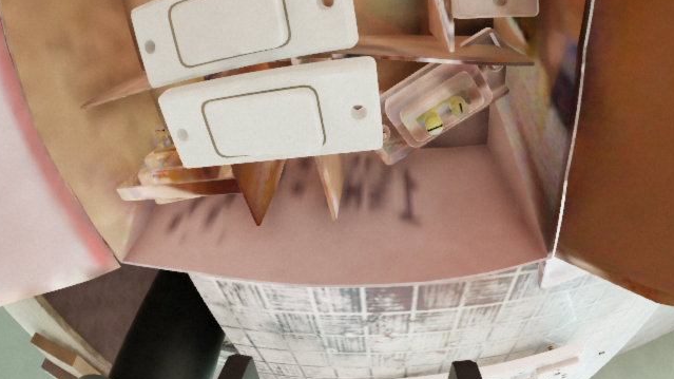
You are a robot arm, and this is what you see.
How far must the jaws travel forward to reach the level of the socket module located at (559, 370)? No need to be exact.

9 centimeters

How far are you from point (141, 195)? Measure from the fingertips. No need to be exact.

10 centimeters

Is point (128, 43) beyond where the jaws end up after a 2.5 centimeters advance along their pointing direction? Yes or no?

yes

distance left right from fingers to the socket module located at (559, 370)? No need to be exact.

right 18 centimeters

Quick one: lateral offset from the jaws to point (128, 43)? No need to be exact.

left 10 centimeters

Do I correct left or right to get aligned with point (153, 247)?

left

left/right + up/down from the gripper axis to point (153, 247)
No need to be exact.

left 8 centimeters, up 4 centimeters

